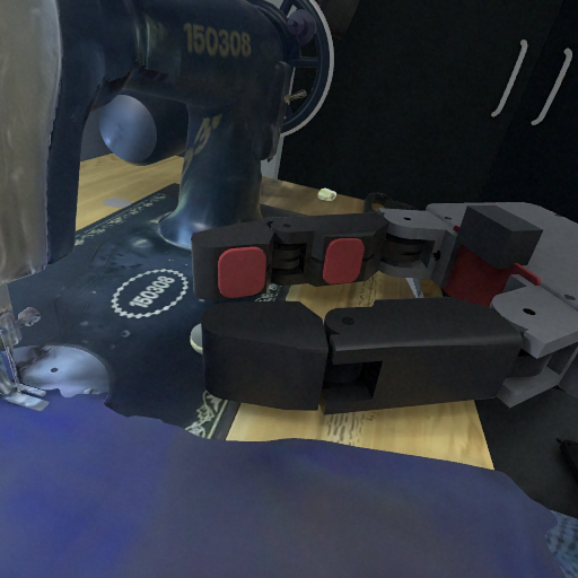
Of pixel (x=278, y=128) and pixel (x=35, y=449), the one farther from the camera is pixel (x=278, y=128).
Pixel (x=202, y=403) is at a depth of 7 in.
The vector from pixel (x=182, y=294) to pixel (x=35, y=449) has a length of 5 in.
In this photo, of pixel (x=536, y=463) and pixel (x=182, y=294), the one closer to the camera is pixel (x=182, y=294).
